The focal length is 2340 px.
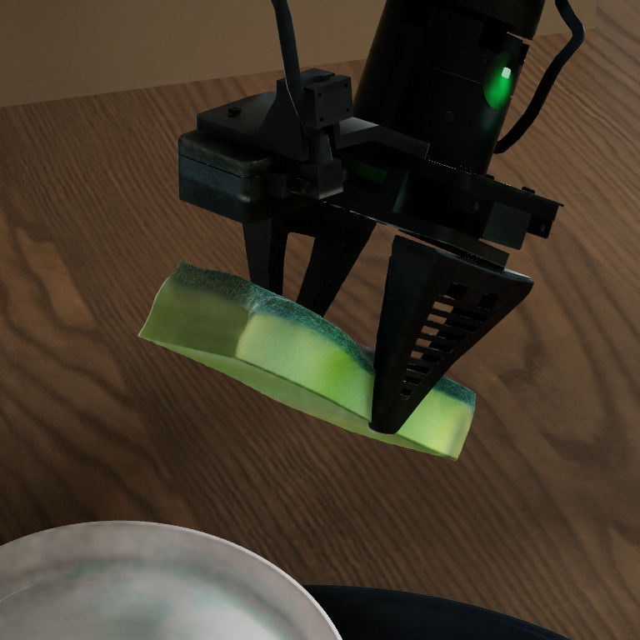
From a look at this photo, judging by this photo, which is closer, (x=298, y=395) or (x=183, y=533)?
(x=298, y=395)

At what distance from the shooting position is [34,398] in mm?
1180

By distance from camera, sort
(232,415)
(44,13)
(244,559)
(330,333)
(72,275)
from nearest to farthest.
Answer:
(330,333)
(244,559)
(232,415)
(72,275)
(44,13)

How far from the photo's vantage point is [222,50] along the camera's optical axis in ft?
4.87

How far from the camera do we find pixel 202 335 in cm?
83.6

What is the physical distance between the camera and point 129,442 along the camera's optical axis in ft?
3.76

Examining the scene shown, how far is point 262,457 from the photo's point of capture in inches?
44.62

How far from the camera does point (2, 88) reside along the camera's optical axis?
1457 millimetres

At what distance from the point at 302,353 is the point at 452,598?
24.6 centimetres

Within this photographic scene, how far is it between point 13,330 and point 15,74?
0.27 meters

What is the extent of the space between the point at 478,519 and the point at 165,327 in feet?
0.93

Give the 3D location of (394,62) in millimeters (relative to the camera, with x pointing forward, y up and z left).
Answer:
(860, 94, -27)

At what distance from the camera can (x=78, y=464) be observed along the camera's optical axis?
113.0 cm

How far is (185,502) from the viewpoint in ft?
3.62

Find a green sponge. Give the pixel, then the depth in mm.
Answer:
[315,349], 831 mm

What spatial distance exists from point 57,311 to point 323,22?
336mm

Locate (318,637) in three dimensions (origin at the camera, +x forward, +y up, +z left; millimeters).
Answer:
(971, -132, 1)

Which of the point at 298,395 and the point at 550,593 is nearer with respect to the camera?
the point at 298,395
